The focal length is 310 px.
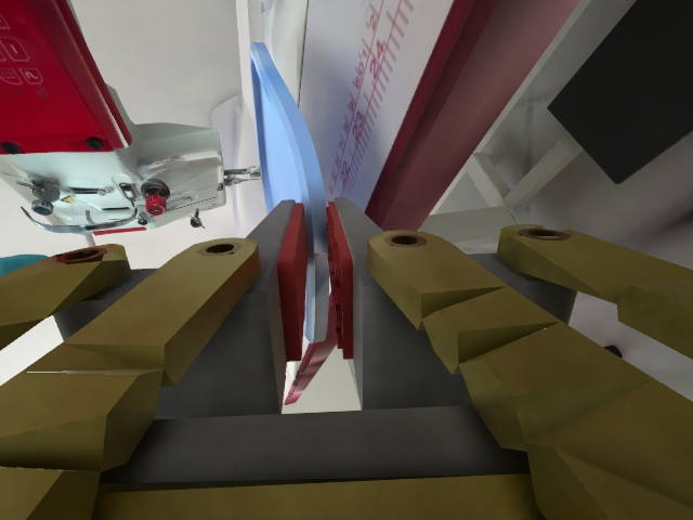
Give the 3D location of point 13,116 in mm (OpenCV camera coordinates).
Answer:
(-227, -98, 194)

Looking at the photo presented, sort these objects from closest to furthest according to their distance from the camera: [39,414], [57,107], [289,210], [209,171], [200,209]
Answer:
[39,414]
[289,210]
[57,107]
[209,171]
[200,209]

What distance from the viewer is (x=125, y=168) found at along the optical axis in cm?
25.7

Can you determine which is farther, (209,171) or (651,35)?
(651,35)

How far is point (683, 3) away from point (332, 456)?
82.0 cm

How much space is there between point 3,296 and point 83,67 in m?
0.233

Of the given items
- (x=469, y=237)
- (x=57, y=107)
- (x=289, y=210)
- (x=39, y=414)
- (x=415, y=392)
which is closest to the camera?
(x=39, y=414)

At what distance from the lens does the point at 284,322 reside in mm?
57

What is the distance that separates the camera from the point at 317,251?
10.8 centimetres

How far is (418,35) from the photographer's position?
83mm

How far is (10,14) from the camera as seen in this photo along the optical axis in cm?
15.0

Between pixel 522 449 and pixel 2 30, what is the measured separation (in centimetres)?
27.6

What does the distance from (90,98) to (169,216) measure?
0.508 ft

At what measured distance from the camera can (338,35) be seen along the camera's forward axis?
130 mm

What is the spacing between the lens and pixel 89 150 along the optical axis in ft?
0.760

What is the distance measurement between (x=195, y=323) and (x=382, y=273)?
2.2 cm

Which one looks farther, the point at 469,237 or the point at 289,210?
the point at 469,237

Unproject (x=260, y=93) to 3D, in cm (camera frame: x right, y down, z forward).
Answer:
(-5.3, -10.2, 18.7)

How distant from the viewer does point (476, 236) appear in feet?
2.682

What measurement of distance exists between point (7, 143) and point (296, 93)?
0.214 m

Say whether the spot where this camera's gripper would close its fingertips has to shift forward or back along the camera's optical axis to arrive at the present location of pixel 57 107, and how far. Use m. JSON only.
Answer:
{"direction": "forward", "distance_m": 0.090}

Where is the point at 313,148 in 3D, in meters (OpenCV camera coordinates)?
(-0.011, -0.037, 0.104)

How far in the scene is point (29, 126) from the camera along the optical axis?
0.202 m

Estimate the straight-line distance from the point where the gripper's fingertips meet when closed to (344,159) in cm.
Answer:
5.3

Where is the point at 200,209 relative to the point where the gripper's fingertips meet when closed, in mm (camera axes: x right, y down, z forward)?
(-164, -51, 251)

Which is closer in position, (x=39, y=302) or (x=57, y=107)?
(x=39, y=302)

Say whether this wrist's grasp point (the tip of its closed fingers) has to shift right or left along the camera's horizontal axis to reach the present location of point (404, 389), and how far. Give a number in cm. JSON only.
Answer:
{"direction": "right", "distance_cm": 1.9}
